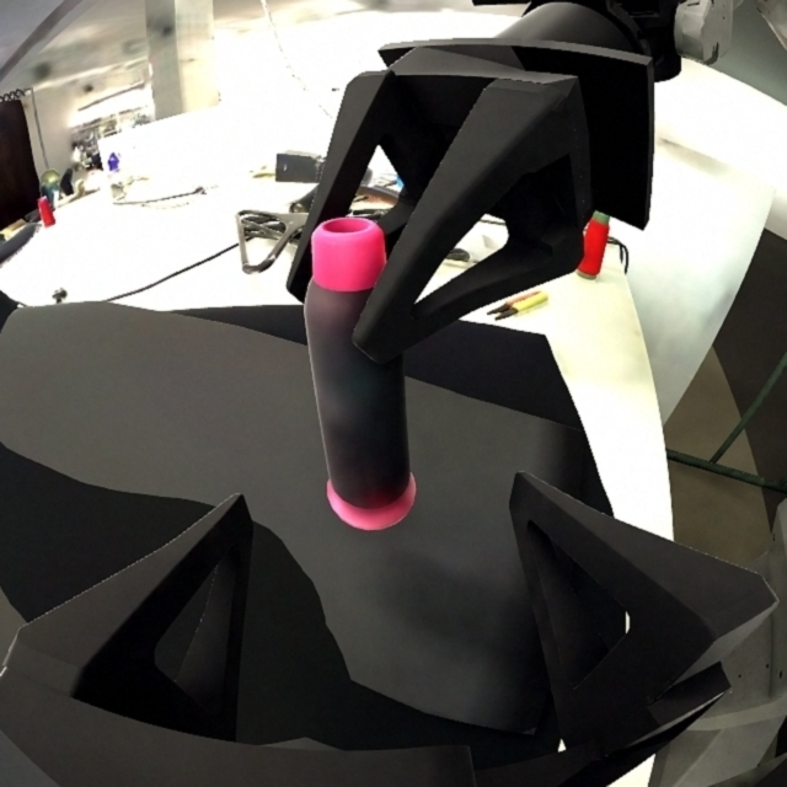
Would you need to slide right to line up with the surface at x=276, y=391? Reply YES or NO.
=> NO
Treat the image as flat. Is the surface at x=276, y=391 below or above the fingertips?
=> above
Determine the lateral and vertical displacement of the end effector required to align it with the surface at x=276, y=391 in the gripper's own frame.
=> 7.8cm to the left; 6.3cm down
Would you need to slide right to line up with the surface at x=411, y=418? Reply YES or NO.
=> YES
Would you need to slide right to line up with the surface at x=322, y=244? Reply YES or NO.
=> NO
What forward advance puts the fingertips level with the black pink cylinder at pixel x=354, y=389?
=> approximately 1.9cm
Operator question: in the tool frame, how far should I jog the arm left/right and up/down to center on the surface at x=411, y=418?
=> 2.9cm to the right; 7.9cm down
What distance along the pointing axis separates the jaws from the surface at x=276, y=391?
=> approximately 19.5cm
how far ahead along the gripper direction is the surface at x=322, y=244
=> approximately 1.8cm
